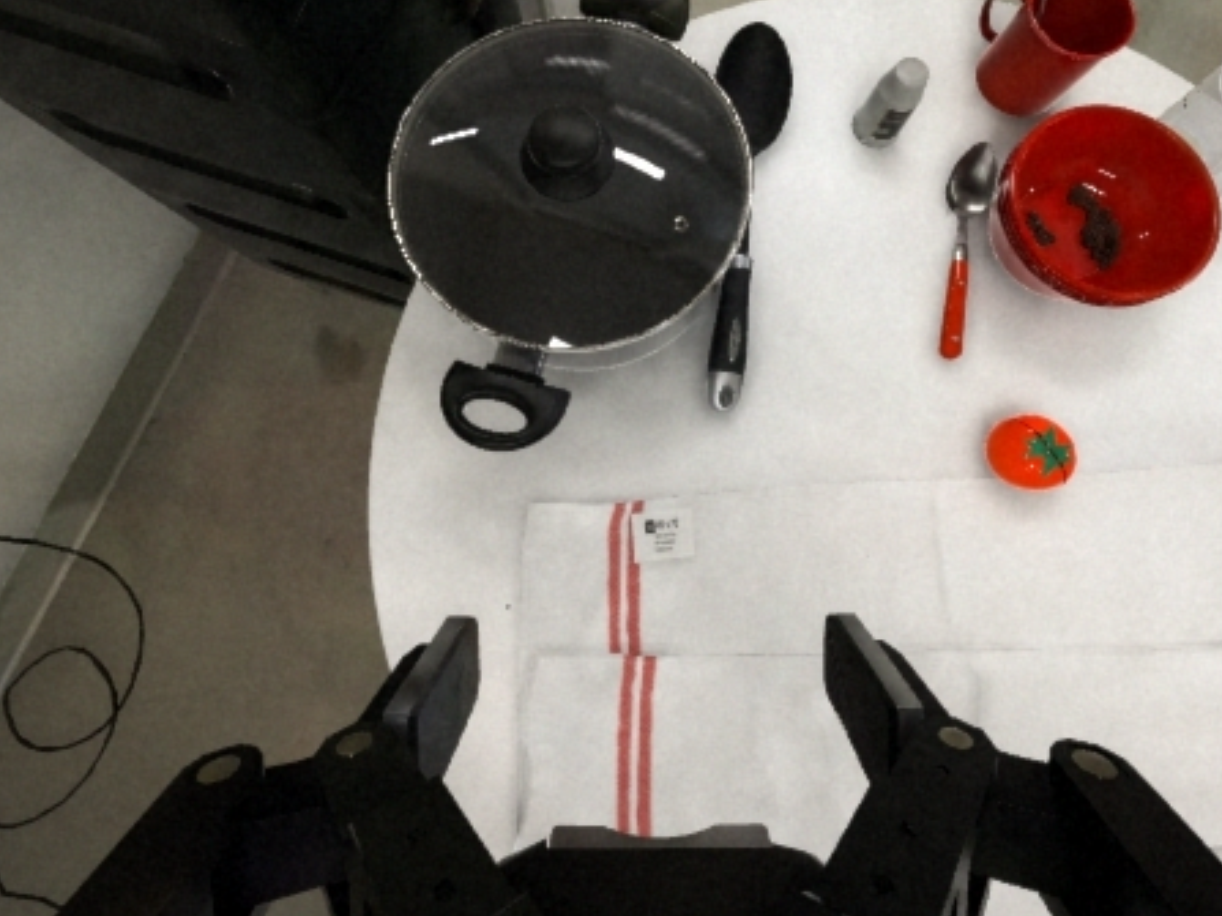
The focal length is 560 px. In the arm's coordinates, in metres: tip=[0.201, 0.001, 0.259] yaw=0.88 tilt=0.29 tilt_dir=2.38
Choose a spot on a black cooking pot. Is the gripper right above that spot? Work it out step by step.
Black cooking pot: pixel (518, 392)
Going straight down, the gripper lands at: (640, 533)
Error right in the picture ~ -0.078 m
Error up in the picture ~ 0.095 m
Picture right, in the arm's axes = (cos(yaw), sin(yaw)) = (cos(0.88), sin(0.88)) = (0.637, 0.771)
Picture up, in the arm's axes = (-sin(yaw), cos(yaw)) = (-0.771, 0.637)
Move = error right * picture right + error up * picture up = -0.078 * (0.637, 0.771) + 0.095 * (-0.771, 0.637) = (-0.123, 0.000) m
Target = tip + move = (0.201, 0.001) + (-0.123, 0.000) = (0.078, 0.001) m
Length of the move = sqrt((-0.123)**2 + 0.000**2) = 0.123 m
Lined up (within 0.02 m)? 0.123 >= 0.02, so no
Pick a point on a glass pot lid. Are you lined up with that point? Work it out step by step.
Glass pot lid: pixel (635, 203)
Going straight down, the gripper lands at: (640, 533)
Error right in the picture ~ -0.005 m
Error up in the picture ~ 0.214 m
Picture right, in the arm's axes = (cos(yaw), sin(yaw)) = (cos(0.88), sin(0.88)) = (0.637, 0.771)
Picture up, in the arm's axes = (-sin(yaw), cos(yaw)) = (-0.771, 0.637)
Move = error right * picture right + error up * picture up = -0.005 * (0.637, 0.771) + 0.214 * (-0.771, 0.637) = (-0.168, 0.132) m
Target = tip + move = (0.201, 0.001) + (-0.168, 0.132) = (0.033, 0.133) m
Length of the move = sqrt((-0.168)**2 + 0.132**2) = 0.214 m
Lined up (within 0.02 m)? 0.214 >= 0.02, so no
